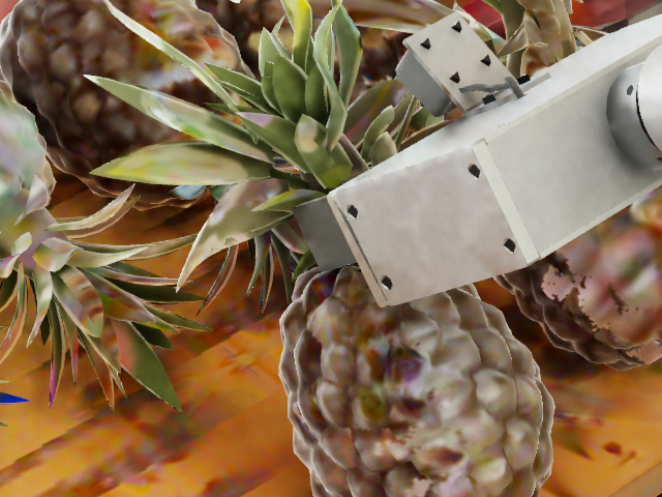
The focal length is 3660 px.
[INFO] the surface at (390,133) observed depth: 5 feet.
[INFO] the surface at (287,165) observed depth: 5 feet.
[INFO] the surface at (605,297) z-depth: 5 feet.
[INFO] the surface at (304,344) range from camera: 4 feet.
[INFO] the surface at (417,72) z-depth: 4 feet.
